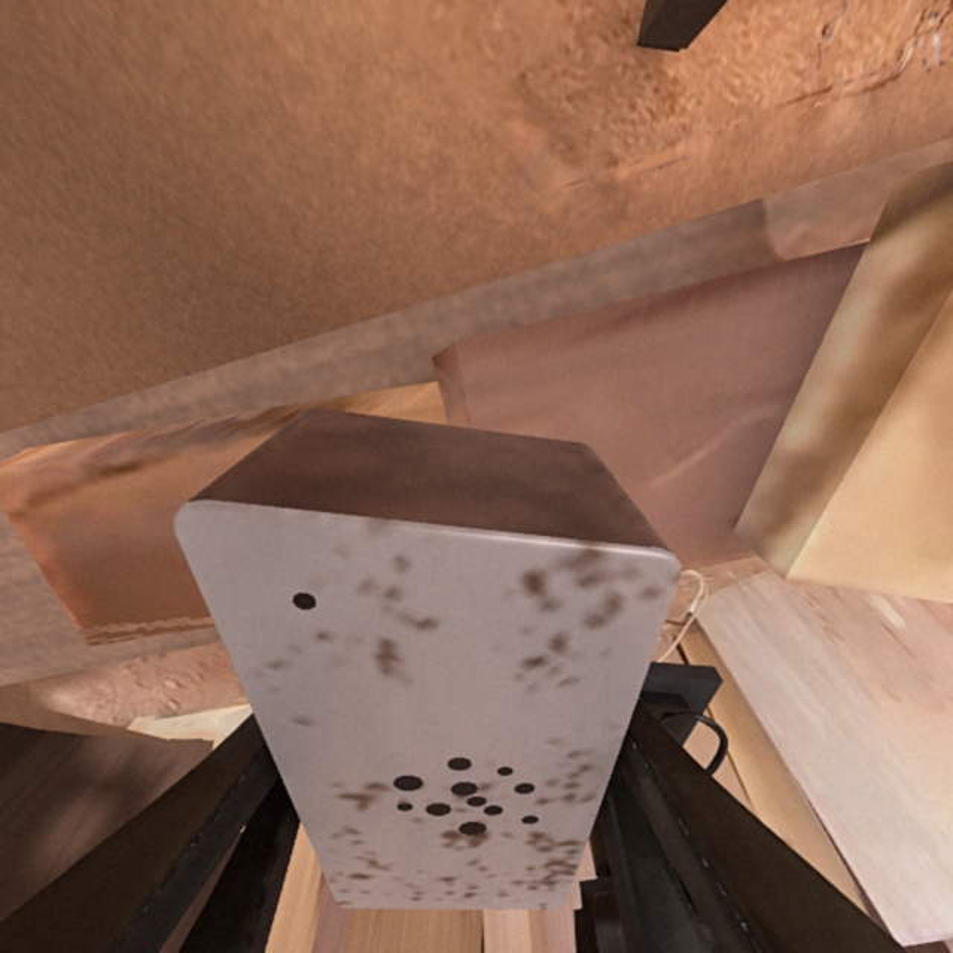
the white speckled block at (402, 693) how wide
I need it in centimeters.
Maybe 6.2 cm.
